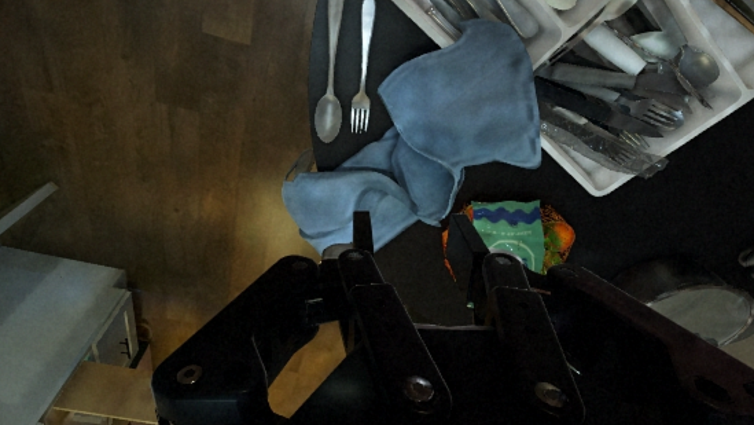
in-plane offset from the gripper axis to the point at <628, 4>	right by 27.4 centimetres, up by 11.5 centimetres
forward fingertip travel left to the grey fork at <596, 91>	33.2 centimetres
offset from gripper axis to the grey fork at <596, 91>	right by 27.3 centimetres, up by 2.3 centimetres
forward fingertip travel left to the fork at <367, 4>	34.8 centimetres
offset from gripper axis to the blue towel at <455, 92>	right by 9.3 centimetres, up by 2.5 centimetres
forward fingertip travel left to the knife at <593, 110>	33.2 centimetres
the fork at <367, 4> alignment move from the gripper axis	left by 1.0 centimetres, up by 11.8 centimetres
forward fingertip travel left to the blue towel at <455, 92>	30.5 centimetres
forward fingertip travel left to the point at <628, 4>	31.9 centimetres
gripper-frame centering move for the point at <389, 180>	right by 2.6 centimetres, down by 10.2 centimetres
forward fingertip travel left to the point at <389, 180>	35.4 centimetres
